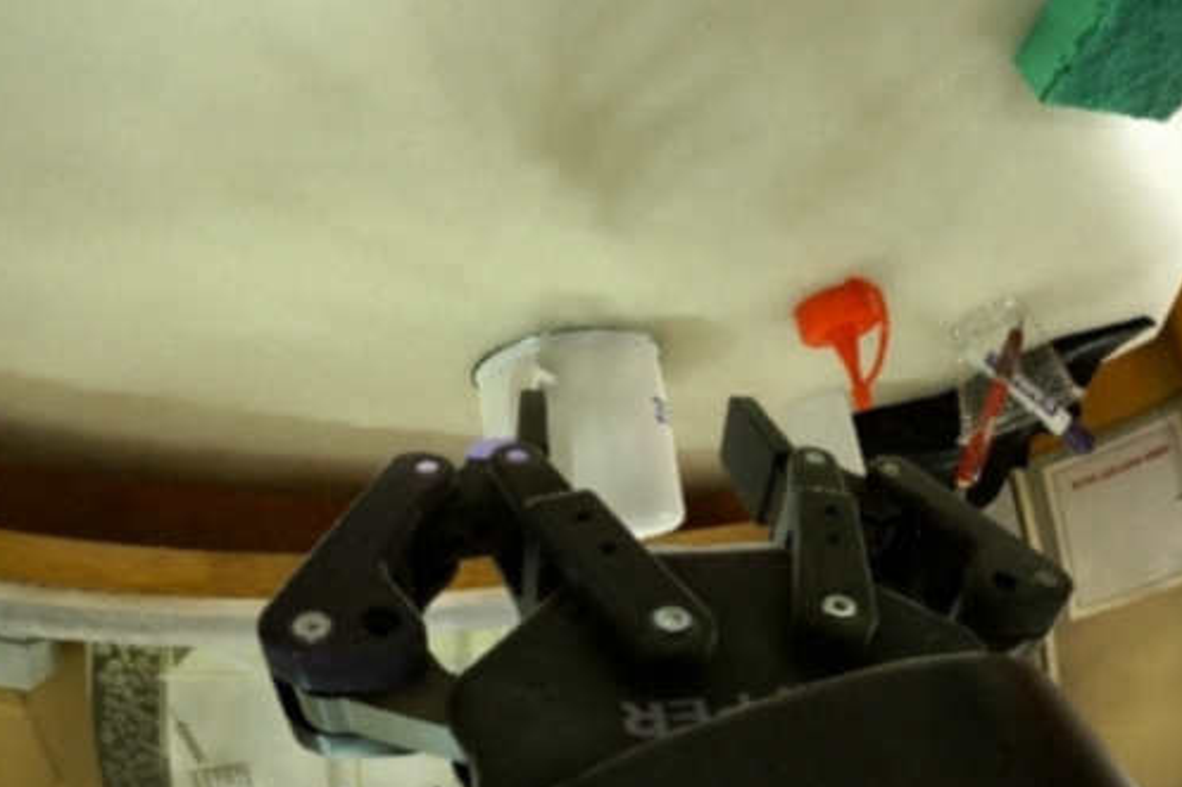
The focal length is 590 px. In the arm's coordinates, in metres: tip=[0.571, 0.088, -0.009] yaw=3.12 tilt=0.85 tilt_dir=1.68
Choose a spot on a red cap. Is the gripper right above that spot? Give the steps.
Red cap: pixel (852, 305)
Where the gripper would land: (599, 242)
Error right in the picture ~ 0.122 m
Error up in the picture ~ -0.041 m
Picture right, in the arm's axes = (cos(yaw), sin(yaw)) = (cos(3.12), sin(3.12)) = (-1.000, 0.022)
Picture up, in the arm's axes = (-sin(yaw), cos(yaw)) = (-0.022, -1.000)
Move = error right * picture right + error up * picture up = 0.122 * (-1.000, 0.022) + (-0.041) * (-0.022, -1.000) = (-0.121, 0.044) m
New position = tip + move = (0.571, 0.088) + (-0.121, 0.044) = (0.450, 0.132) m
Distance to move = sqrt((-0.121)**2 + 0.044**2) = 0.129 m
Lined up (within 0.02 m)? 0.129 >= 0.02, so no
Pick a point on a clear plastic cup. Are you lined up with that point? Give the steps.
Clear plastic cup: pixel (1007, 364)
Where the gripper would land: (599, 242)
Error right in the picture ~ 0.254 m
Error up in the picture ~ -0.076 m
Picture right, in the arm's axes = (cos(yaw), sin(yaw)) = (cos(3.12), sin(3.12)) = (-1.000, 0.022)
Picture up, in the arm's axes = (-sin(yaw), cos(yaw)) = (-0.022, -1.000)
Move = error right * picture right + error up * picture up = 0.254 * (-1.000, 0.022) + (-0.076) * (-0.022, -1.000) = (-0.252, 0.082) m
New position = tip + move = (0.571, 0.088) + (-0.252, 0.082) = (0.319, 0.170) m
Distance to move = sqrt((-0.252)**2 + 0.082**2) = 0.265 m
Lined up (within 0.02 m)? 0.265 >= 0.02, so no
